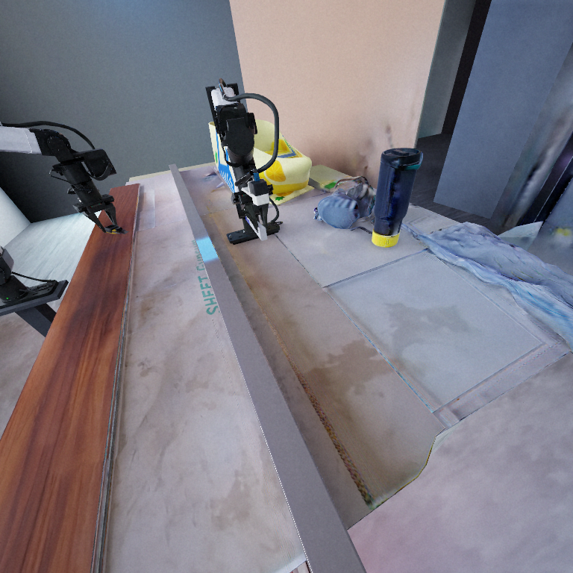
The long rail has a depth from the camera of 31.4cm.
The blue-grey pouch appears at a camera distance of 86.2cm.
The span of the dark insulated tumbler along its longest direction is 22.8cm.
